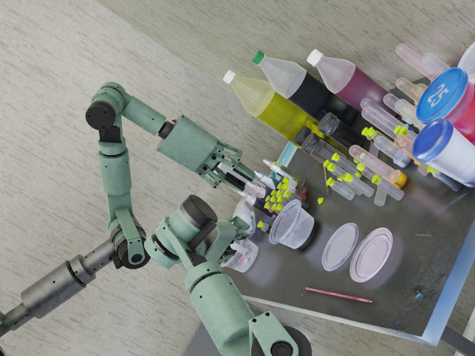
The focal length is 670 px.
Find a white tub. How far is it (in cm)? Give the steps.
Pixel: (460, 154)
Endpoints: (450, 177), (474, 146)
Size in the image = √((474 − 450)² + (177 − 146)²) = 39 px
Real size ≈ 5.6 cm
Depth = focal length × real size / size in the image = 670 × 5.6 / 39 = 96.2 cm
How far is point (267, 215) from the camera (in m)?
1.65
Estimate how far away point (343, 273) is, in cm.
117.1
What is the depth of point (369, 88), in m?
1.31
